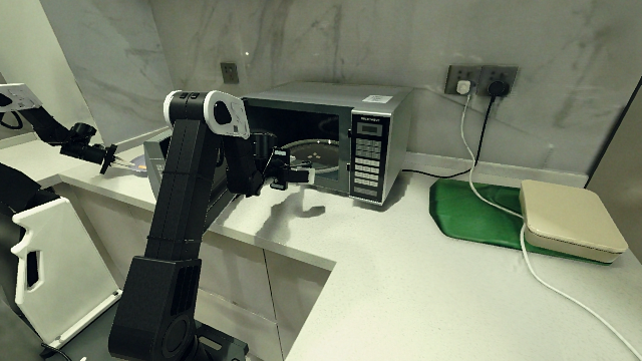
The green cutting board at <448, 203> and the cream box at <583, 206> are three hundred three millimetres apart.
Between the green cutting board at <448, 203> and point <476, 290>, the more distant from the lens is the green cutting board at <448, 203>.
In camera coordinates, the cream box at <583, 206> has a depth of six hundred sixty-three millimetres.
